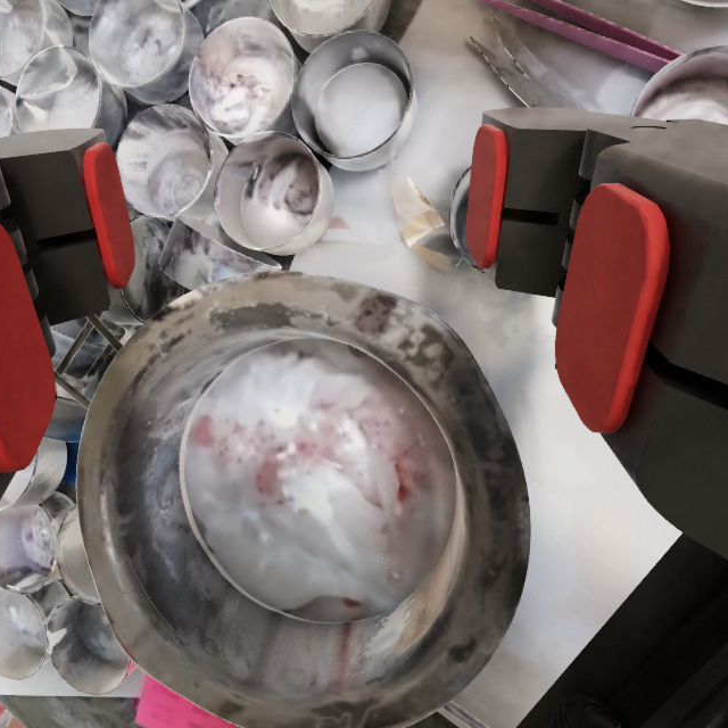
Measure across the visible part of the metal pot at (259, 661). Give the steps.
Real size ≈ 14.2 cm
Edge pixels: (76, 499), (528, 499)
Size in the image = 528 - 76 = 452 px
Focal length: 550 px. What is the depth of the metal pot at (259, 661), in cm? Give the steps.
Distance from the camera = focal length · real size / size in the image = 550 · 14.2 / 452 = 17.3 cm
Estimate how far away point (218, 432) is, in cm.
20.4
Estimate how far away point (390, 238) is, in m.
0.201
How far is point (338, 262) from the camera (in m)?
0.207
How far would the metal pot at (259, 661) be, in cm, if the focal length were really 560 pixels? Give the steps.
Distance from the camera = focal length · real size / size in the image = 560 · 14.2 / 452 = 17.6 cm
